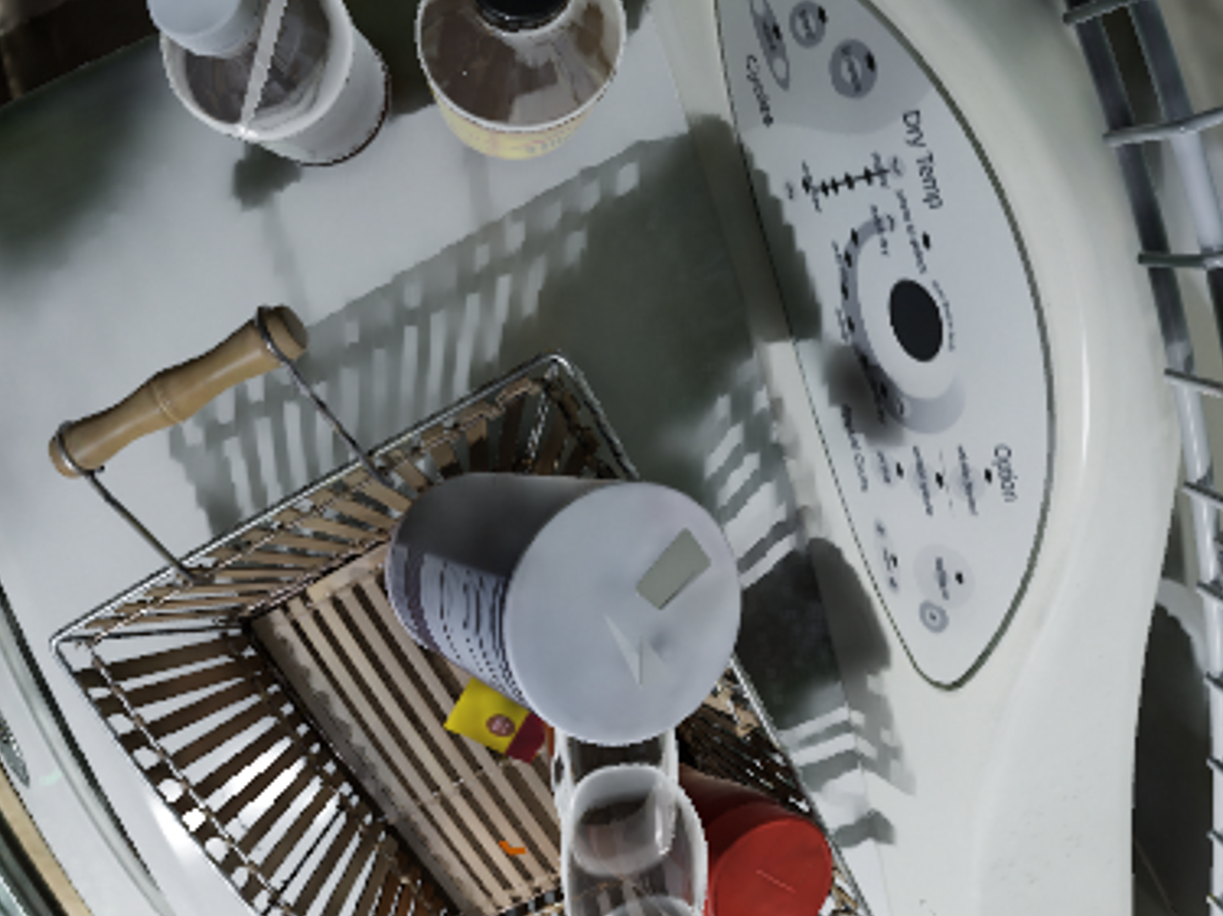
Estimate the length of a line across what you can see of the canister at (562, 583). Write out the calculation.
Real span ~ 8.1 cm
Edges: (555, 726), (568, 476)
Apparent span = sqrt((568 - 555)**2 + (726 - 476)**2) = 250 px
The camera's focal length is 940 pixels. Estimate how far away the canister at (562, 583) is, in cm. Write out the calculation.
Depth = focal length * real span / apparent span = 940 * 8.1 / 250 = 30.5 cm
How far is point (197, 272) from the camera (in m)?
0.430
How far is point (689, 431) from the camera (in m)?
0.455
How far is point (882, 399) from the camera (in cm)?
38.0
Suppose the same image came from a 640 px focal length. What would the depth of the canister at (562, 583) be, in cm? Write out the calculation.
Depth = focal length * real span / apparent span = 640 * 8.1 / 250 = 20.7 cm
